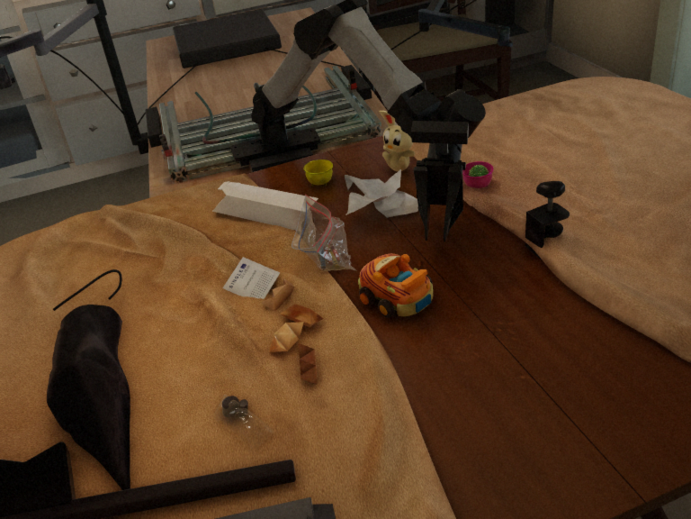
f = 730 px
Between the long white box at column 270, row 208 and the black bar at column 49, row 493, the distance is 64.6cm.
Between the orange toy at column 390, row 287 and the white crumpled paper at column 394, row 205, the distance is 30.9cm.
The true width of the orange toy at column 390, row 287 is 11.2cm.
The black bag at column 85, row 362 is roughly 10.8cm across.
